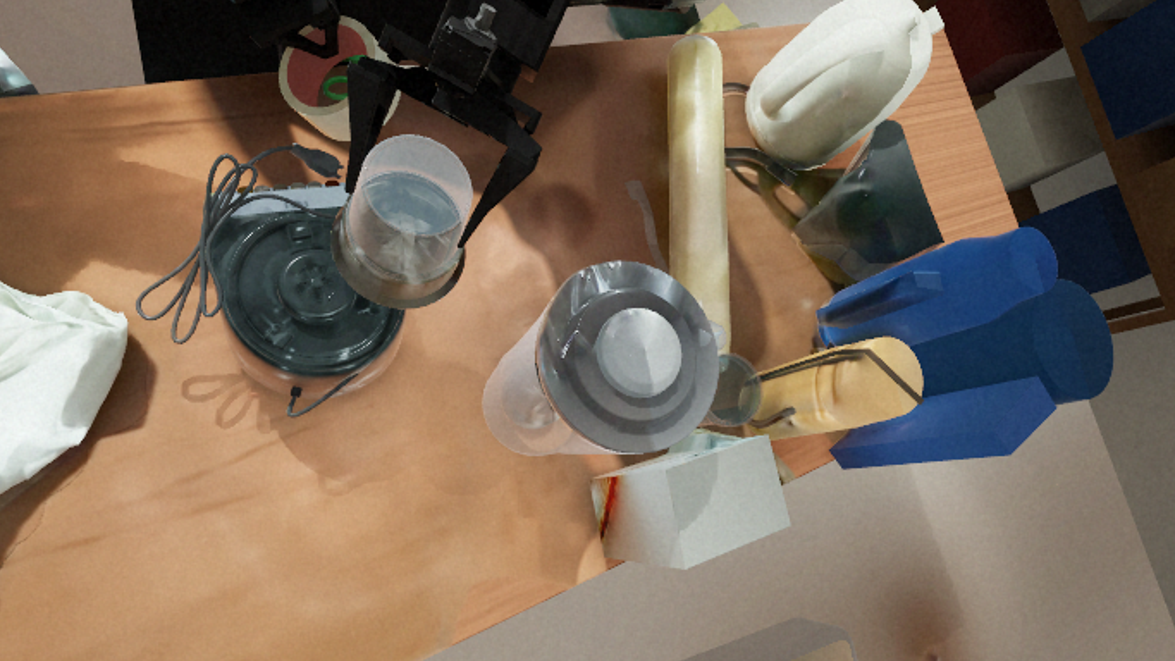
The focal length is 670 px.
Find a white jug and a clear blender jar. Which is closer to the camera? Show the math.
White jug: pixel (885, 52), depth ≈ 72.5 cm
Clear blender jar: pixel (627, 367), depth ≈ 45.3 cm
Depths: 45.3 < 72.5
Closer to the camera: clear blender jar
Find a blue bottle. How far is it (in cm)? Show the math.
Location: (924, 284)
Edges: (819, 332), (1054, 254)
Size in the image = √((1054 − 819)² + (332 − 254)²) = 248 px
Actual size ≈ 27.1 cm
Distance = focal length × actual size / size in the image = 670 × 27.1 / 248 = 73.2 cm
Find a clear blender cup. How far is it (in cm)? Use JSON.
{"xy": [401, 207], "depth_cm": 41.9}
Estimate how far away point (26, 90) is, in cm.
77.6
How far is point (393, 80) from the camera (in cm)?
42.7
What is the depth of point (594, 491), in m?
0.71
